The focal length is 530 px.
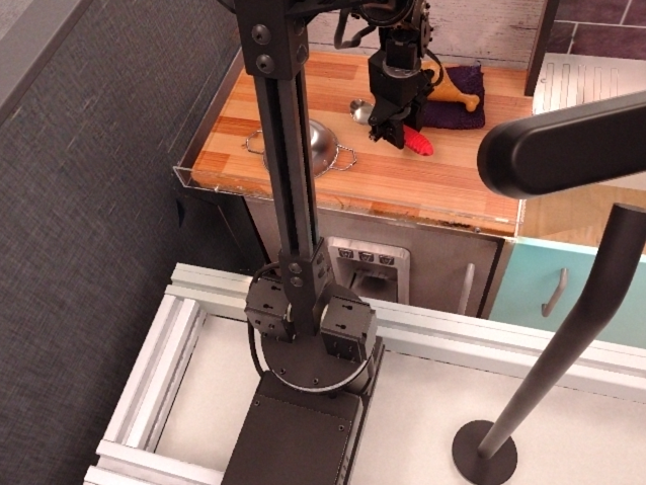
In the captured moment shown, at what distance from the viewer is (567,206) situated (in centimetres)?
72.5

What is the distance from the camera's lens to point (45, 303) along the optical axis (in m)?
0.569

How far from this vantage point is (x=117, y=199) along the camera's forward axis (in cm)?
65.6

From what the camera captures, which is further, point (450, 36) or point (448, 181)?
point (450, 36)

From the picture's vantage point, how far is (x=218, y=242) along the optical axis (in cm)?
94.5

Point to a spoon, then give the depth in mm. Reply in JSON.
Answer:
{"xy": [421, 142], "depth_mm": 614}

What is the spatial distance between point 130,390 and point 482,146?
478 mm

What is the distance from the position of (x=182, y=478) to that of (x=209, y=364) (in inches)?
5.06

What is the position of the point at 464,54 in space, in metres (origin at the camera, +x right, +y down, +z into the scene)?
(0.186, -0.248, 0.702)

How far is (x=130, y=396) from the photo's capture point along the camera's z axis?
54.9 cm

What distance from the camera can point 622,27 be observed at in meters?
0.651

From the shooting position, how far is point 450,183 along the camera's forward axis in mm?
624

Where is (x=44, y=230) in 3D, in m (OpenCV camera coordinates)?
(-0.287, -0.013, 0.550)

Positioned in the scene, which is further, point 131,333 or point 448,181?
point 131,333

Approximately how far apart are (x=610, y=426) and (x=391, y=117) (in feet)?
1.238

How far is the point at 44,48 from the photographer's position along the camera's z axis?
506 millimetres

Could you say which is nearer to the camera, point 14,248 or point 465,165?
point 14,248

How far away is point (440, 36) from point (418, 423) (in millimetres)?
477
